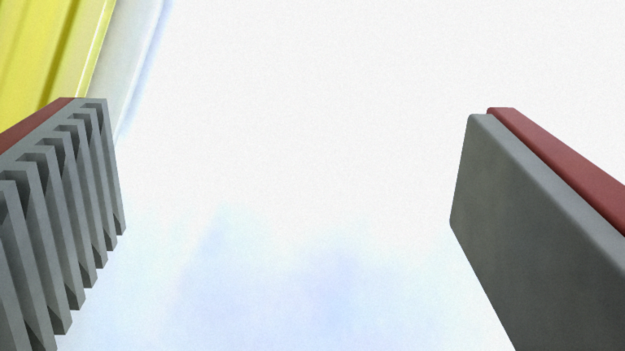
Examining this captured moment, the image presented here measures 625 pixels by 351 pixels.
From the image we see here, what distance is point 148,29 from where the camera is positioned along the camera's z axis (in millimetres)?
175

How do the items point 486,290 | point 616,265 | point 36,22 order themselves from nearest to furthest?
point 616,265
point 486,290
point 36,22

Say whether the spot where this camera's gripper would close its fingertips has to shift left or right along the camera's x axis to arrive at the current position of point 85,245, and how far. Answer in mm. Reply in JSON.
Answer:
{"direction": "left", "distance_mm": 24}

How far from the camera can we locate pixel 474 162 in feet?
0.218

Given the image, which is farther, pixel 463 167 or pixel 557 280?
pixel 463 167

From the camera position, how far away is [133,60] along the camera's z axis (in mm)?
177

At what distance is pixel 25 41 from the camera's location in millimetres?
173

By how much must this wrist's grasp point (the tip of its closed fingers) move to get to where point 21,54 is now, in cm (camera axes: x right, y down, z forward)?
(-9.8, -4.1, 10.2)

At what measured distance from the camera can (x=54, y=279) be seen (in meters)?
0.052

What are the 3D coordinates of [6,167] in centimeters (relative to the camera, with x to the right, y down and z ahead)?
(-2.8, -0.1, 4.6)

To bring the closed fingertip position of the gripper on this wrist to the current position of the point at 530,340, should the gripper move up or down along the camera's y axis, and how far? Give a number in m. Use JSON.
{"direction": "down", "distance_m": 0.018}

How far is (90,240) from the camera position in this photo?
0.063 metres

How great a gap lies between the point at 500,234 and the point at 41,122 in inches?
2.16

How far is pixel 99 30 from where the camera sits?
0.173 m

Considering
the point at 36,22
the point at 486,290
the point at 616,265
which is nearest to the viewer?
the point at 616,265

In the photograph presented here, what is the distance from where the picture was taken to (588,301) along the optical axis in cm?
4.1

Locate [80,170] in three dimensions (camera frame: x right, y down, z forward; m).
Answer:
(-0.027, -0.001, 0.059)

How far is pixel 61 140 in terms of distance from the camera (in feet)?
0.175

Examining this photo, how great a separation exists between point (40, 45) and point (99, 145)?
13.5 cm

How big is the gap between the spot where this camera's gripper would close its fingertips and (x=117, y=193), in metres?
0.025

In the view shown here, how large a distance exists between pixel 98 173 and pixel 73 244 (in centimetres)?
1.1

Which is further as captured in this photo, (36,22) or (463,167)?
(36,22)

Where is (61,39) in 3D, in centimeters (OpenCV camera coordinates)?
(-8.7, -4.7, 17.3)

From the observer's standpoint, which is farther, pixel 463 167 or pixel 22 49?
pixel 22 49

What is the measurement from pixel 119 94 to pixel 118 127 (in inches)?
0.49
